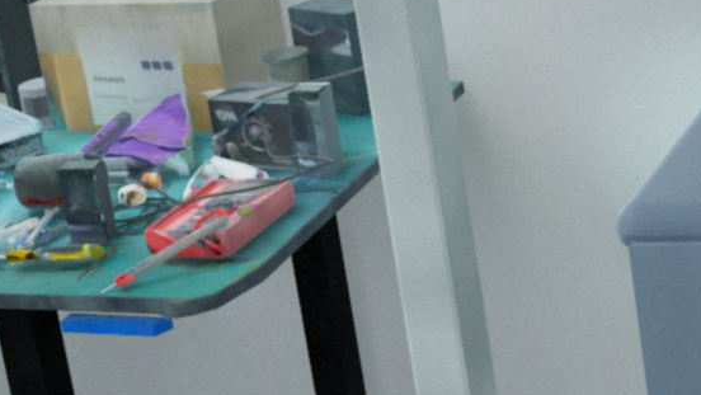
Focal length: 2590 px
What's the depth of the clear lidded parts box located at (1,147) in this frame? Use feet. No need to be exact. 11ft.
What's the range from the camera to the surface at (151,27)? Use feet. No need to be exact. 11ft.
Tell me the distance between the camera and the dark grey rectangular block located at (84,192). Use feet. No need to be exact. 10ft.
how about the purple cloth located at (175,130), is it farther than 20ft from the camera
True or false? False.
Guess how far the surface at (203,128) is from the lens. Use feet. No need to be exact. 11ft.
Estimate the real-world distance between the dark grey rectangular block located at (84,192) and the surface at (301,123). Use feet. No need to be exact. 1ft.
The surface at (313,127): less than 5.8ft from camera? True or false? False.
